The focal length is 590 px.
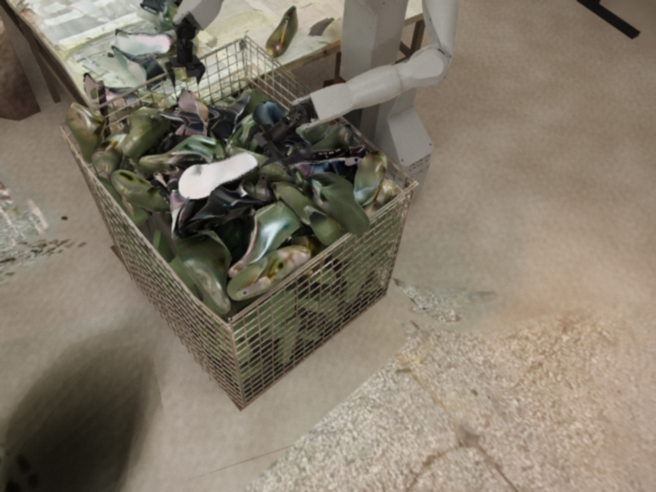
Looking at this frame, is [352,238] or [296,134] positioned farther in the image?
[296,134]

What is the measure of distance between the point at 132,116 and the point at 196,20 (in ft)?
1.35

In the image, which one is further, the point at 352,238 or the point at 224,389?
the point at 224,389

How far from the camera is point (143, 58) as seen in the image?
7.954 feet

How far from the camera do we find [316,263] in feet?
5.99

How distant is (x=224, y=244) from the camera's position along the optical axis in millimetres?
1843

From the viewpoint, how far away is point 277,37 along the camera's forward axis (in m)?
2.61

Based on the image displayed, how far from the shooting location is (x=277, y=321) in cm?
194.1

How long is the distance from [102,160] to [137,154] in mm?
118

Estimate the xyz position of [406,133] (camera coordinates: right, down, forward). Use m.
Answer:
(0.369, -0.530, 2.776)

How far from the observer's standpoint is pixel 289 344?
7.033ft

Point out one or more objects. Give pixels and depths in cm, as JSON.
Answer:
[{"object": "grey wire basket", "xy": [154, 295], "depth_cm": 228.0}]

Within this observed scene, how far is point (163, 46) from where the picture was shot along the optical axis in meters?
2.49

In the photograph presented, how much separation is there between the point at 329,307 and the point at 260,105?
78.5cm

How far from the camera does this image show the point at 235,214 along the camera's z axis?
184.4cm

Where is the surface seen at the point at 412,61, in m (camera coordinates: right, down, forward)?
(0.259, -0.569, 1.809)

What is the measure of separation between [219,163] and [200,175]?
0.07m

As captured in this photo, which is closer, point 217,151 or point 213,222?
point 213,222
